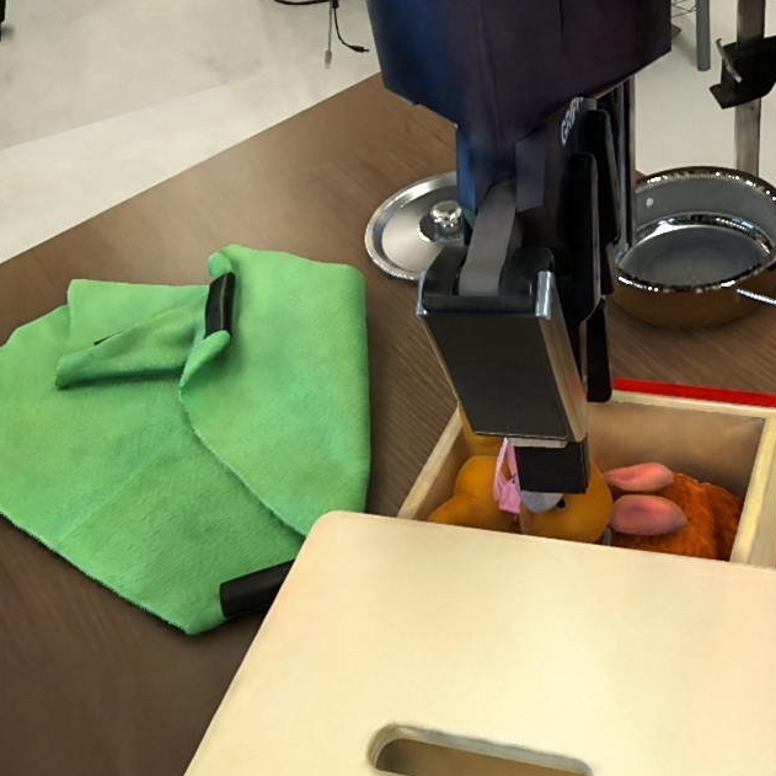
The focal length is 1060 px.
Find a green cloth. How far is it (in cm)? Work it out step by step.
Pixel: (176, 417)
Opposite edges: (55, 552), (343, 264)
Apparent size = sqrt((343 - 55)^2 + (552 - 264)^2) = 407 px
Real size: about 19.8 cm
Depth = focal length * real size / apparent size = 1060 * 19.8 / 407 = 51.6 cm
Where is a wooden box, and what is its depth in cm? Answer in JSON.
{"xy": [482, 642], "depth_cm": 29.1}
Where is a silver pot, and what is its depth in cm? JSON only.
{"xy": [711, 225], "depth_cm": 56.6}
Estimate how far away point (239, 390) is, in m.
0.53
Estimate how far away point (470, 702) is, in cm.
27.9
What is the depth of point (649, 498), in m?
0.35
